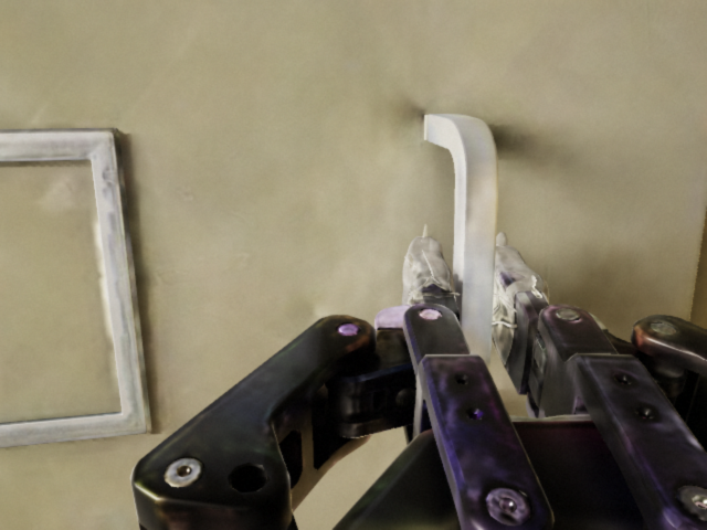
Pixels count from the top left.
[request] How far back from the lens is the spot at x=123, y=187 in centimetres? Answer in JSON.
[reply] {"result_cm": 15.9}
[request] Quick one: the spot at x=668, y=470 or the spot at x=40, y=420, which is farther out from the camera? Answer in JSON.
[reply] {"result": "spot at x=40, y=420"}
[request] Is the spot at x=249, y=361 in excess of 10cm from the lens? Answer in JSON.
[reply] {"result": true}
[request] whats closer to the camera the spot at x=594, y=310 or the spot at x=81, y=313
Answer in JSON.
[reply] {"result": "spot at x=81, y=313"}
